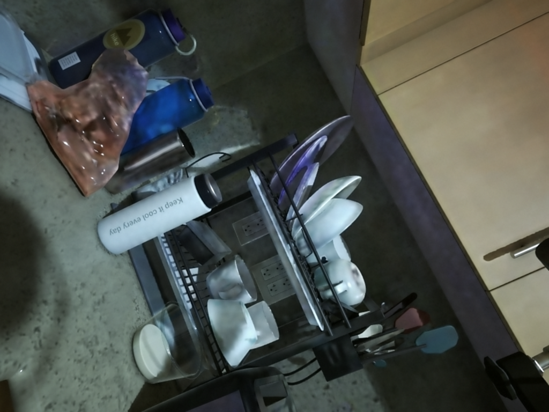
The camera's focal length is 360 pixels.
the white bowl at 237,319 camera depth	27.5 inches
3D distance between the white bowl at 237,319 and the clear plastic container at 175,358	5.2 inches
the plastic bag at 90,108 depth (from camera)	25.7 inches
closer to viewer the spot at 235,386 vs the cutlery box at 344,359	the spot at 235,386
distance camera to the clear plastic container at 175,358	25.8 inches
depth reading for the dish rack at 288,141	27.8 inches
